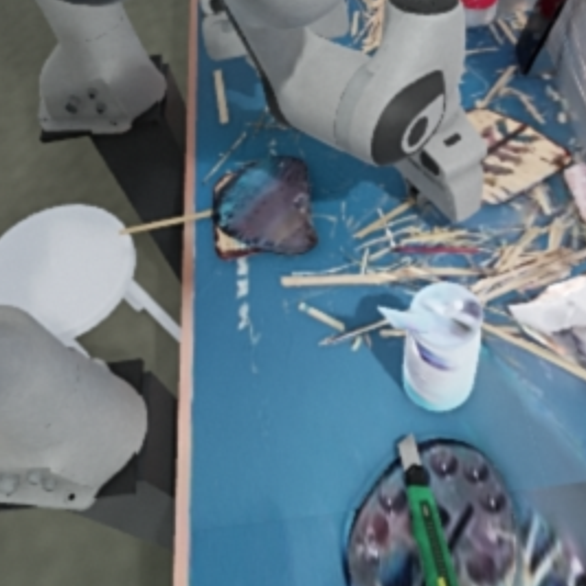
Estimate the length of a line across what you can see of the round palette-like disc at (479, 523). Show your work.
Actual span ≈ 7.5 cm
Edges: (443, 534), (513, 513)
Span in the image = √((513 − 443)² + (534 − 513)²) = 73 px
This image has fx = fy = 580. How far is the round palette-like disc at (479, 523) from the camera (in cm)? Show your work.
Distance from the camera = focal length × actual span ÷ span in the image = 580 × 7.5 ÷ 73 = 59.6 cm
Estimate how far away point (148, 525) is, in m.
0.89
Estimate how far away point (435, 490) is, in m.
0.62
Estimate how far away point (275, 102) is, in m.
0.61
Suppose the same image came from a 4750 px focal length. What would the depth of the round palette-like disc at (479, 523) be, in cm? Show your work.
Distance from the camera = focal length × actual span ÷ span in the image = 4750 × 7.5 ÷ 73 = 488.0 cm
